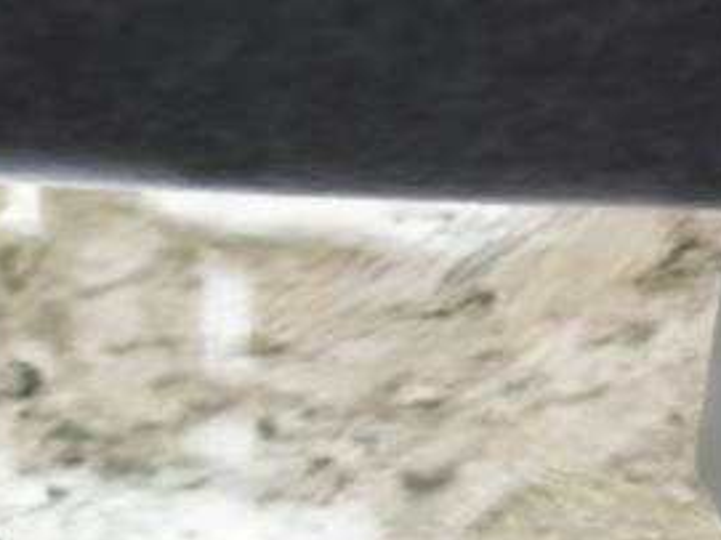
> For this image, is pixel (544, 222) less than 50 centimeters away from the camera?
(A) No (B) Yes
(B) Yes
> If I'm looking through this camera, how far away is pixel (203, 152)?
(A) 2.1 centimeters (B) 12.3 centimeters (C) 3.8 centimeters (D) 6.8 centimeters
(B) 12.3 centimeters
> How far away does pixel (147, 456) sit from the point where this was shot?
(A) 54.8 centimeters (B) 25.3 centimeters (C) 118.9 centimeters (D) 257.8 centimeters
(B) 25.3 centimeters
